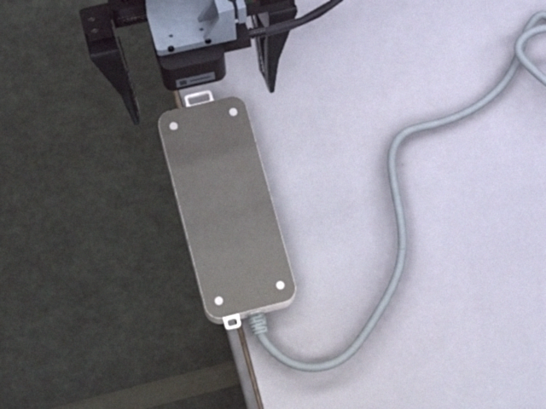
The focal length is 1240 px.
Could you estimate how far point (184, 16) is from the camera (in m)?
0.79

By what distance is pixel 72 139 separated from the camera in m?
1.63

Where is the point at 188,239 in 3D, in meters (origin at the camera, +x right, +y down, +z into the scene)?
(-0.063, 0.026, 0.925)

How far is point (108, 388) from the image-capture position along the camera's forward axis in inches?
61.23

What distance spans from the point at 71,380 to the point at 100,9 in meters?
0.78

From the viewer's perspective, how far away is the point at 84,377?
155.7 cm

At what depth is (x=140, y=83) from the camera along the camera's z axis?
1657mm

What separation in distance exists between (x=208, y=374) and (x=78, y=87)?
0.42m

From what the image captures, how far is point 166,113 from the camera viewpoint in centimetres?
94.8

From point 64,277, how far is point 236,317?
71.7 cm

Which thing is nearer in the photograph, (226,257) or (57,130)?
(226,257)

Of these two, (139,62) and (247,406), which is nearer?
(247,406)

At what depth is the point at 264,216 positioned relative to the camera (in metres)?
0.93

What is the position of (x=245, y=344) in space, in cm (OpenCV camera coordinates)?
(-2.1, 10.8, 95.4)

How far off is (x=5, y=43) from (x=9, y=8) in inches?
2.04

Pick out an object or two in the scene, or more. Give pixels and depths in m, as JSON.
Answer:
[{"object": "grey power cord", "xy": [273, 350], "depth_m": 0.916}, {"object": "power strip", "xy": [258, 273], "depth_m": 0.921}]

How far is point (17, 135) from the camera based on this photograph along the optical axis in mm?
1630

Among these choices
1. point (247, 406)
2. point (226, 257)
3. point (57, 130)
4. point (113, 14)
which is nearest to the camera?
point (113, 14)
